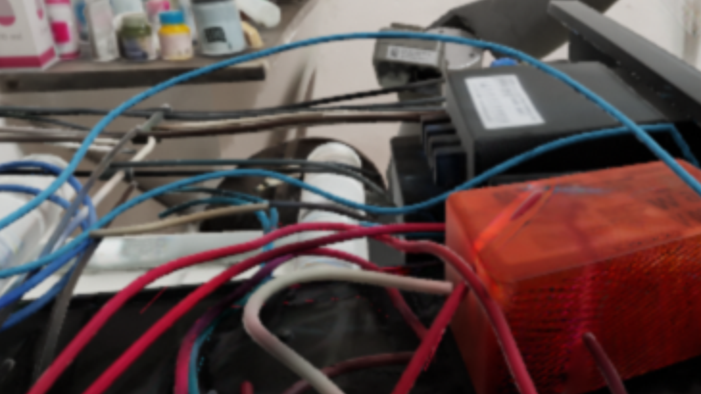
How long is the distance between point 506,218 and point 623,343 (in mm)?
35

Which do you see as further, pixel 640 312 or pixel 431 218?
pixel 431 218

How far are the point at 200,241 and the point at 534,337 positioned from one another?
537 mm

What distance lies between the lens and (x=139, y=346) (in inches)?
5.87

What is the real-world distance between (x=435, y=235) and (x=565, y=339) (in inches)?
2.62

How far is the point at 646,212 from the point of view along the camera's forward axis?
0.14 m

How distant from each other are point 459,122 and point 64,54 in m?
0.77

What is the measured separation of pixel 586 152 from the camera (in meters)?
0.19

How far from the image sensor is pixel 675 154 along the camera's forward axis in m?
0.19

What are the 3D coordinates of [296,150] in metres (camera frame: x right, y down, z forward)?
(-0.103, -0.094, 1.504)

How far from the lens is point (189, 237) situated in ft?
2.12

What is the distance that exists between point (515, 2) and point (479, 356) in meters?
0.46

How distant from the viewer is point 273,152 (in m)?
1.50

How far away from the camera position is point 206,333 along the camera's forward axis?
6.90 inches

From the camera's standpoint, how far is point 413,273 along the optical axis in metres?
0.19

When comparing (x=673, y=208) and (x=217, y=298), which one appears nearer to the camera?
(x=673, y=208)

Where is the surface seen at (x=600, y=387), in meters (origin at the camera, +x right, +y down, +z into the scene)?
(0.051, 0.039, 0.138)

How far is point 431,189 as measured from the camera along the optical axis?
0.21m

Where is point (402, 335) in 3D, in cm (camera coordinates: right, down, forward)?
(1.3, 3.3, 16.9)

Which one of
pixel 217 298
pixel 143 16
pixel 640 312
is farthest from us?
pixel 143 16

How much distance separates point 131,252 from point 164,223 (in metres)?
0.46

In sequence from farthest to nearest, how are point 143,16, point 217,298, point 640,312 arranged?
point 143,16 → point 217,298 → point 640,312

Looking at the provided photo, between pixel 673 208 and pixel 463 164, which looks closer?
pixel 673 208
